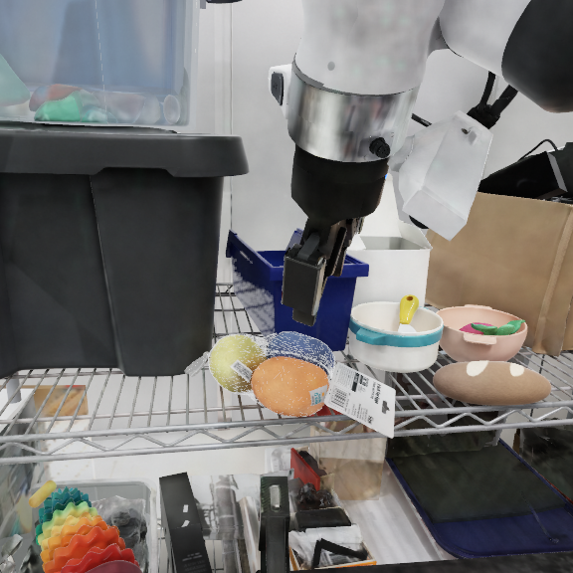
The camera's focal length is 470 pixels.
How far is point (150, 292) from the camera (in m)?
0.544
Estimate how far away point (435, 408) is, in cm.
53.3
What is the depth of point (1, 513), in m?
0.910
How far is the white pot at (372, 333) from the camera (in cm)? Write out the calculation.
Real size: about 11.5 cm
Edge pixels: (350, 329), (438, 344)
Apparent size = sqrt((438 - 350)^2 + (344 - 329)^2) = 89 px
Depth = focal length * real size / apparent size = 470 * 11.5 / 89 = 60.7 cm
